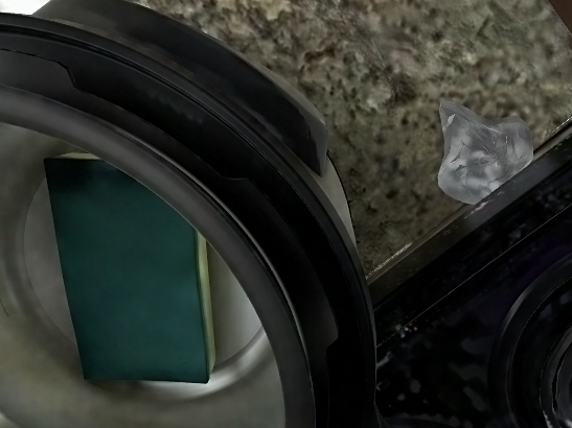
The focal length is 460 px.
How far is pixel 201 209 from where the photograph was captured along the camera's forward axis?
0.12m

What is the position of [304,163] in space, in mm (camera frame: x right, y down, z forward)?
(7, -18, 160)

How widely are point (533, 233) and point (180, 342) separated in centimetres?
22.5

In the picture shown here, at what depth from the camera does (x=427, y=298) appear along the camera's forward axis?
11.35 inches

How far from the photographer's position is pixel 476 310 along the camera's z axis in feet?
0.96

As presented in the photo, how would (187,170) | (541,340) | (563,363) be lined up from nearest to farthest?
(187,170) < (563,363) < (541,340)

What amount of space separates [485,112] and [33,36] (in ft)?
0.90

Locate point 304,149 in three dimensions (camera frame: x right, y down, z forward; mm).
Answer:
(7, -22, 161)

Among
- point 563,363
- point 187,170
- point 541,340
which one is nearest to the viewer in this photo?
point 187,170

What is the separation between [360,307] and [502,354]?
20.2 cm

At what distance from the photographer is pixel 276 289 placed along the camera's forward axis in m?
0.13

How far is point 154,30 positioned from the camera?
0.15 m

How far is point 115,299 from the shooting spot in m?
0.25

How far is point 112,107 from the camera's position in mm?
129

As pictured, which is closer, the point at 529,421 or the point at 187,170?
the point at 187,170

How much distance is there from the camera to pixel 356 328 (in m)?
0.15

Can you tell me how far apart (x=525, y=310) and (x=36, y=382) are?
0.984 ft

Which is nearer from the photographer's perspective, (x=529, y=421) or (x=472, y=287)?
(x=472, y=287)

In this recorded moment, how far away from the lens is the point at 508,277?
11.27 inches

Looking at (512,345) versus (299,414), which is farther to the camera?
(512,345)

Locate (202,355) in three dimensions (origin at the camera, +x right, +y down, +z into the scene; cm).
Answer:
(-4.7, 8.0, 25.8)

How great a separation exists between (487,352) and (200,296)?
19.6 cm
